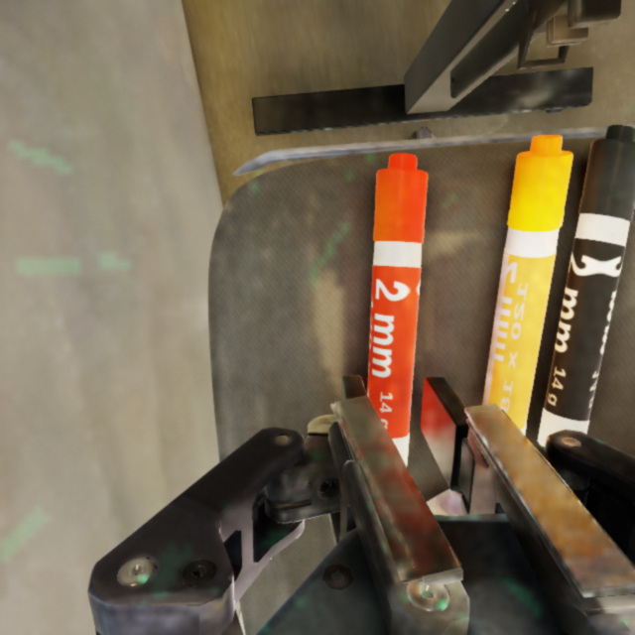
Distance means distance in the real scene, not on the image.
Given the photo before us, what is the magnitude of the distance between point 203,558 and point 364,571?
0.091 feet

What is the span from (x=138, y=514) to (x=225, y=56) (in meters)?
0.800

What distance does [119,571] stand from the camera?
7.6 cm

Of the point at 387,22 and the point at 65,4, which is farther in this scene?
the point at 387,22

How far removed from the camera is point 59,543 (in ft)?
0.863

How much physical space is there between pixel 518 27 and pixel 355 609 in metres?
0.250

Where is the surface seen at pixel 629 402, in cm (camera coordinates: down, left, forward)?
(3.6, -13.1, 19.2)

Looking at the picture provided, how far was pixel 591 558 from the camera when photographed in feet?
0.227

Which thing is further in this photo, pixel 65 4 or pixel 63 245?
pixel 65 4

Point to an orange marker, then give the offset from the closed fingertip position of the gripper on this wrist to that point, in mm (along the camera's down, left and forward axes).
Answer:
(537, 250), offset (-54, -49, -10)

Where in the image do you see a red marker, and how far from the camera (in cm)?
(390, 311), 16.7 cm

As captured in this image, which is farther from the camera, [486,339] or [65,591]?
[65,591]

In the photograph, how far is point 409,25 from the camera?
836mm

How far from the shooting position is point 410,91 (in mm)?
758

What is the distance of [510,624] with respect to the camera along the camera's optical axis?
0.070 metres

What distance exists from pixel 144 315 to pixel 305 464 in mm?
361

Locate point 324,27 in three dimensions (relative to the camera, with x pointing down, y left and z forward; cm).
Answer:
(-52.9, -1.4, 83.6)

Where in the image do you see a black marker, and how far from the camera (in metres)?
(611, 180), 0.153 metres

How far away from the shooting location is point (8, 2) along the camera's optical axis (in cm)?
29.8

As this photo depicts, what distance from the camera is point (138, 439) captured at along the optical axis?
38.2 cm
